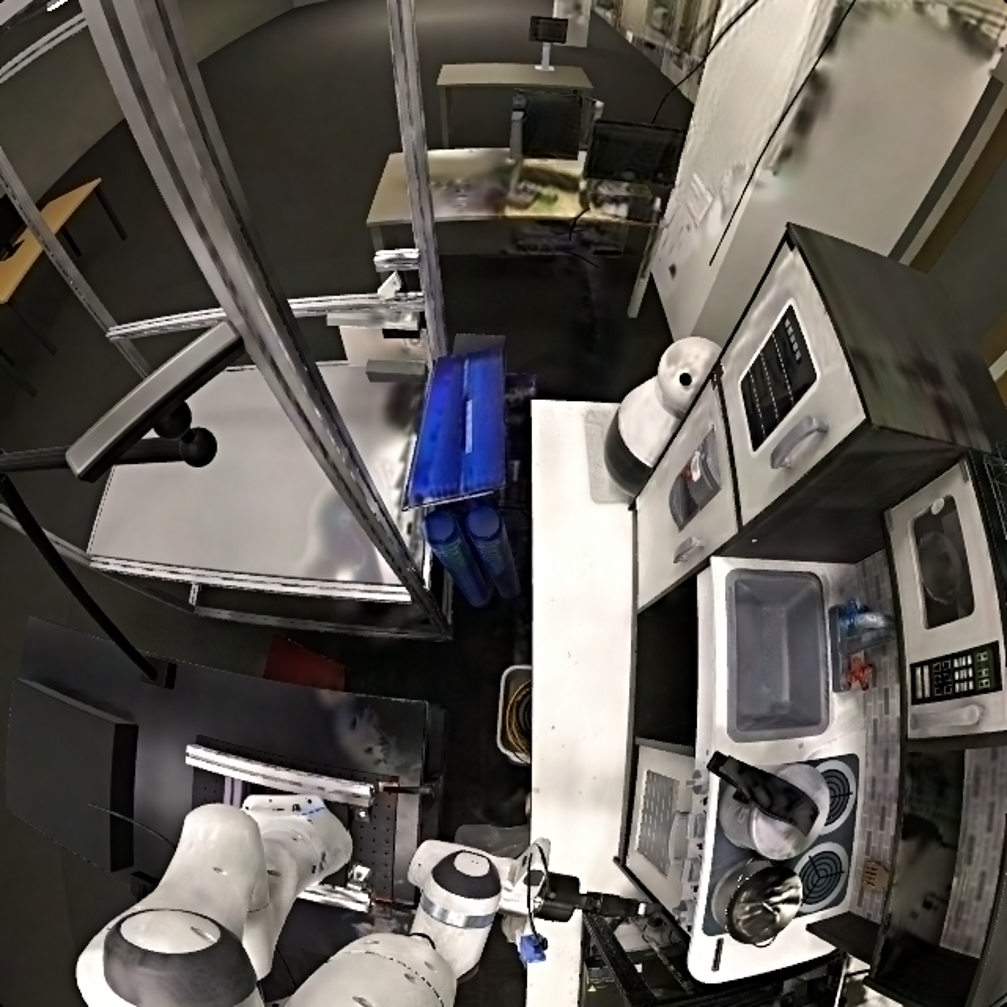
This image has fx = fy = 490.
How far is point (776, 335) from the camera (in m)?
0.519
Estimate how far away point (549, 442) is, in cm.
134.9
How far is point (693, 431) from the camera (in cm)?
82.1
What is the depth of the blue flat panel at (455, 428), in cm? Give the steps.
True size ≈ 20.2 cm
Edges: (423, 428), (505, 428)
Size in the image = 505 - 423 = 82 px
Distance from the camera = focal length * true size / size in the image = 490 * 20.2 / 82 = 120.7 cm
